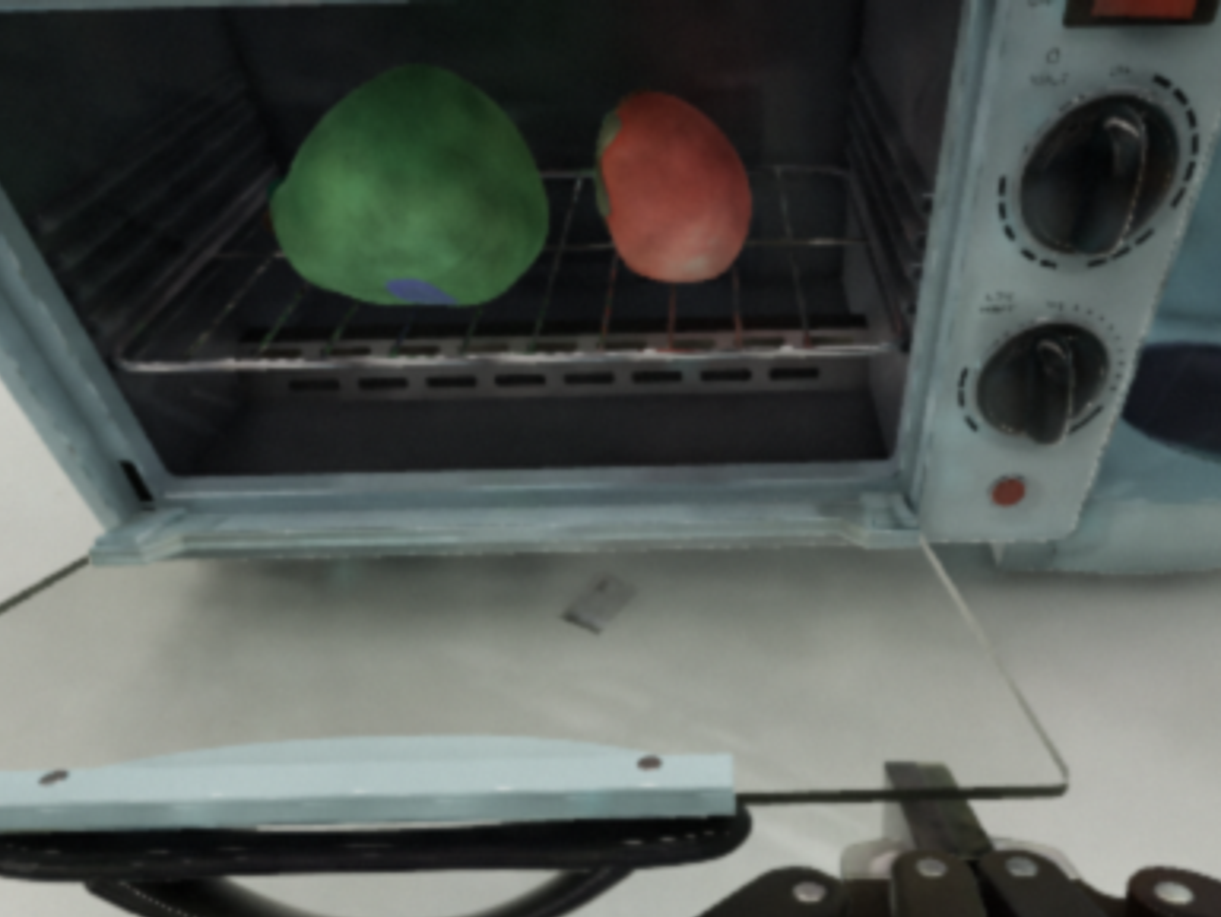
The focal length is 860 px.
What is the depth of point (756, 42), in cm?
33.0
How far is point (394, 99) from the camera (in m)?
0.234
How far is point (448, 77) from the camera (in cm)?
24.5
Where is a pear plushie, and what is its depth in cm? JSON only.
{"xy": [359, 195], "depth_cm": 23.6}
